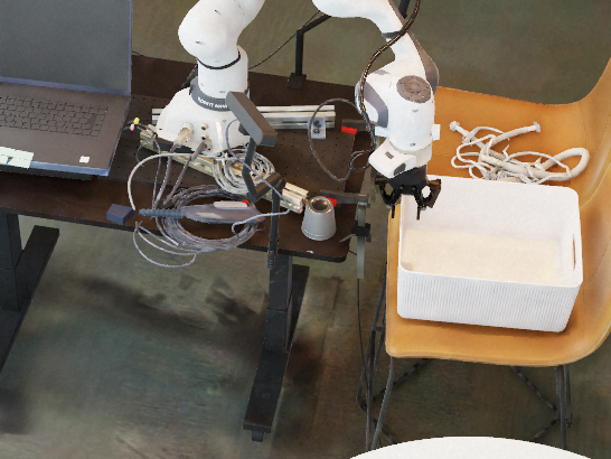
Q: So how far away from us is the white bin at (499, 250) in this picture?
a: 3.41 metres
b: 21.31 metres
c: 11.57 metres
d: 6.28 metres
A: a
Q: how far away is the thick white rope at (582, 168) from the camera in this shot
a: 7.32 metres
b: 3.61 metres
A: b
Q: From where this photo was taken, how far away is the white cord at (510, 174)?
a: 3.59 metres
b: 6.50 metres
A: a
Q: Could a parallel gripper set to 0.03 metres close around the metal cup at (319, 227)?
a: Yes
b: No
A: b
